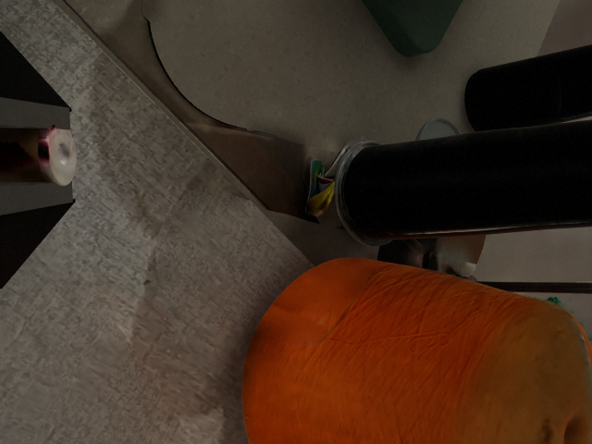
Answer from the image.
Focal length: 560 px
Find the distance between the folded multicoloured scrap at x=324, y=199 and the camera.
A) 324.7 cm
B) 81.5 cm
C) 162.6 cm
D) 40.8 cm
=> D)
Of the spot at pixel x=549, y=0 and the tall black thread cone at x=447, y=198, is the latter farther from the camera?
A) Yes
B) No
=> B)
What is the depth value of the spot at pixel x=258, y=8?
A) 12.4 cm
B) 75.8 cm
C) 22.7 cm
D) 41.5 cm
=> D)
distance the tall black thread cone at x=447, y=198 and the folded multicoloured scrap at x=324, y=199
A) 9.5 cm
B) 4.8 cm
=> A)
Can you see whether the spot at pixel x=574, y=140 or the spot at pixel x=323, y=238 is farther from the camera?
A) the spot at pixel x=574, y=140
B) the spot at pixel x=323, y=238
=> B)
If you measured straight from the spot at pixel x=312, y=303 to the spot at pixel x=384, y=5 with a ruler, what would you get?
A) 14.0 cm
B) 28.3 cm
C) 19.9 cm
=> B)
